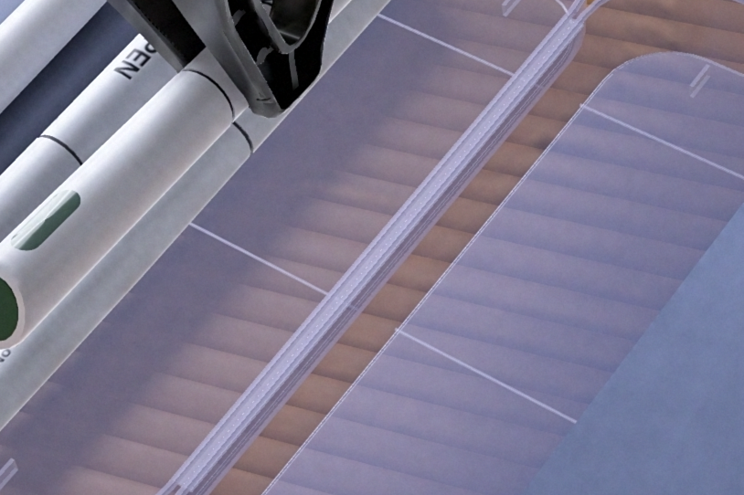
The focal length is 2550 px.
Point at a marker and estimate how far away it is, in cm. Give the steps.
Pixel: (30, 30)
Edge pixels: (2, 22), (46, 64)
Apparent size = sqrt((46 - 2)^2 + (64 - 22)^2) = 61 px
Real size: about 1.1 cm
Depth = focal length * real size / apparent size = 2550 * 1.1 / 61 = 46.0 cm
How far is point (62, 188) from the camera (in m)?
0.393
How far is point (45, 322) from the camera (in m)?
0.437
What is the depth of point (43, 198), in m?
0.457
